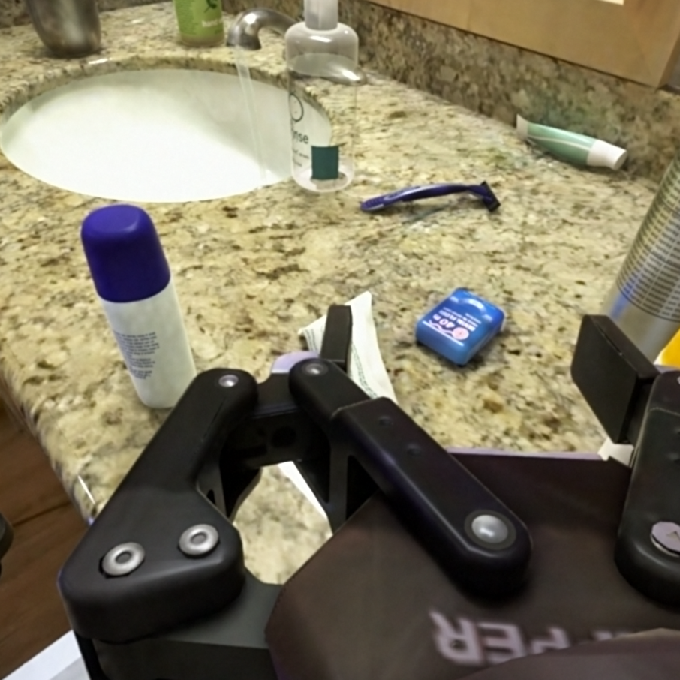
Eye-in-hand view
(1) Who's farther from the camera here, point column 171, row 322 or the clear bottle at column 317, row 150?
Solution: The clear bottle at column 317, row 150, I'd say.
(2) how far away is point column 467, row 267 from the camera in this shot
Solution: Around 40.8 centimetres.
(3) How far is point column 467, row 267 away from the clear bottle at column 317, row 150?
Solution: Roughly 16.6 centimetres in a straight line.
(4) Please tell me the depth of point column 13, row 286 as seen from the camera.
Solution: It's about 38.7 centimetres away.
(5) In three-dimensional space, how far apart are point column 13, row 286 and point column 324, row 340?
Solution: Looks like 34.3 centimetres.
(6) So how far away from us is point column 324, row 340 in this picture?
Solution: That's 13.7 centimetres.
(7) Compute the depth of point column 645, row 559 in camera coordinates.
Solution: Close to 6.9 centimetres.
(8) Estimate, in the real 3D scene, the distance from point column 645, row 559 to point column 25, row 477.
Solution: I get 139.1 centimetres.
